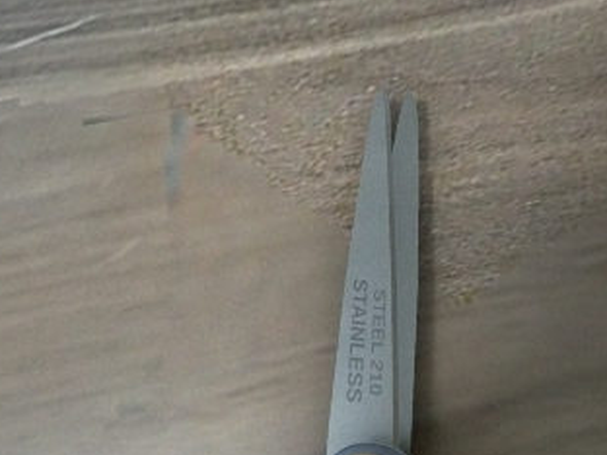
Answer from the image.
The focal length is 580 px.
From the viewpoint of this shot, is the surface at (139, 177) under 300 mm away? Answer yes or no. yes
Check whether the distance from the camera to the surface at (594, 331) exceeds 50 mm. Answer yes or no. yes
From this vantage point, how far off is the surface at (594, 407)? 120 mm
